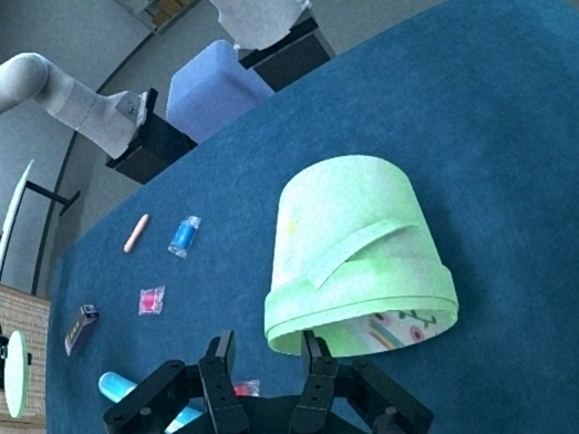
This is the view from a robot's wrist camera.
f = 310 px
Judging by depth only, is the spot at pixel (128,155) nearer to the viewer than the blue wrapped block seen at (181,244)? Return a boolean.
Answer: false
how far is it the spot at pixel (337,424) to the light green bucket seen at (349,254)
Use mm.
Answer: ~92 mm
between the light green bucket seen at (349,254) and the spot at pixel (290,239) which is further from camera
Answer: The spot at pixel (290,239), I'd say.
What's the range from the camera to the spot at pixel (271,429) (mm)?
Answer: That's 102 mm.
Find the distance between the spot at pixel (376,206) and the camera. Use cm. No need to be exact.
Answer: 20 cm or so.
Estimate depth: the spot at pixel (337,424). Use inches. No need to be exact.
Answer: Roughly 4 in.
